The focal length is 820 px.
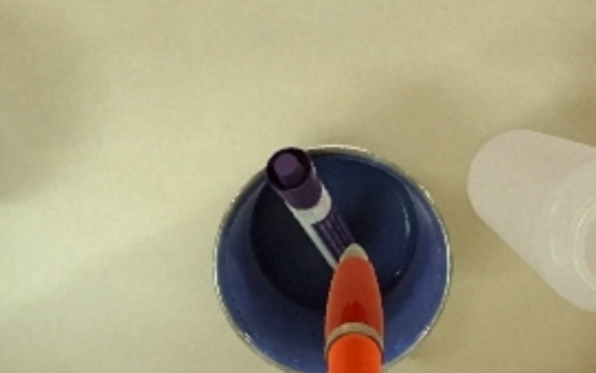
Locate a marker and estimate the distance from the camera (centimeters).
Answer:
[338, 240], 36.3 centimeters

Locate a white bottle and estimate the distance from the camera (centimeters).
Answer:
(564, 200), 25.7 centimeters

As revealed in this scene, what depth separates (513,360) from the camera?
1.389ft

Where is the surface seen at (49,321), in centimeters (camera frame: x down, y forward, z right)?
(7.1, 43.3, -12.9)

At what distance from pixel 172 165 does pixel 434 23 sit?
149 millimetres

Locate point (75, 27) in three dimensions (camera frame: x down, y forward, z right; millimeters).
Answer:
(-77, 413, -107)

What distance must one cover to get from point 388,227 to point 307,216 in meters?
0.10

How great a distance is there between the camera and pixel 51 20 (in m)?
0.41

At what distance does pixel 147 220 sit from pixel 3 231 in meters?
0.07

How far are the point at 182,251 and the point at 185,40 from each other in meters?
0.10

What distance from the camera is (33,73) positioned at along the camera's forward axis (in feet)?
1.37

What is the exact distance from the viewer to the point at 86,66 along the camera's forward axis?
416 millimetres

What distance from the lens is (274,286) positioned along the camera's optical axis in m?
0.42

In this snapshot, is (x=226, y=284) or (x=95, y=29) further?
(x=95, y=29)

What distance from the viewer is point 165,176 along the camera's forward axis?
42.0cm

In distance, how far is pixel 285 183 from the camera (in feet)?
1.01

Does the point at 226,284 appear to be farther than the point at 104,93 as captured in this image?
No

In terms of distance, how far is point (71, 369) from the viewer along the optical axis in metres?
0.44
